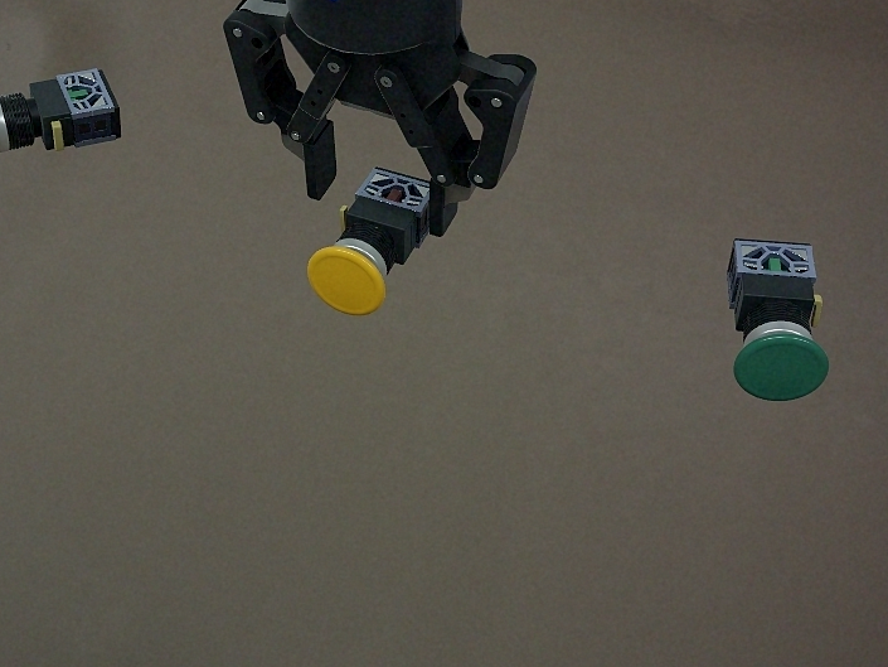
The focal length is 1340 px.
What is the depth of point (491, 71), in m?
0.567
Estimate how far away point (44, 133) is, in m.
0.712
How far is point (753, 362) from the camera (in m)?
0.581
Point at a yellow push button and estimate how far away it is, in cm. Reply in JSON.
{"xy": [347, 269], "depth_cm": 62.0}
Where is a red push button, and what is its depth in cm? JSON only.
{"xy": [92, 111], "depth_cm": 71.1}
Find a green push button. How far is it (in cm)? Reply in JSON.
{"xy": [772, 314], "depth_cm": 58.8}
